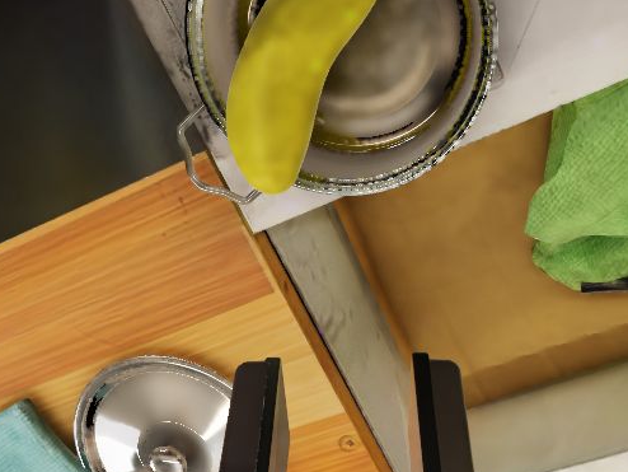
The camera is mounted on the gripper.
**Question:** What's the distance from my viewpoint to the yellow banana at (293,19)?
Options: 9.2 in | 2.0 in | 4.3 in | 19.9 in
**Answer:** 9.2 in

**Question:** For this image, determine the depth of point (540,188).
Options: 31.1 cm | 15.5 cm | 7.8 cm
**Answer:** 31.1 cm

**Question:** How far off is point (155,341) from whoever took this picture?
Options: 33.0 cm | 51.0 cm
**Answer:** 33.0 cm

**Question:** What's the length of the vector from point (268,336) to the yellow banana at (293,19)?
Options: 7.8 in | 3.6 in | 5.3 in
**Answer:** 5.3 in

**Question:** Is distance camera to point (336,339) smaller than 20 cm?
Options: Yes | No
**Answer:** No

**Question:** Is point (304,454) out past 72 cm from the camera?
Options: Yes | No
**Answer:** No

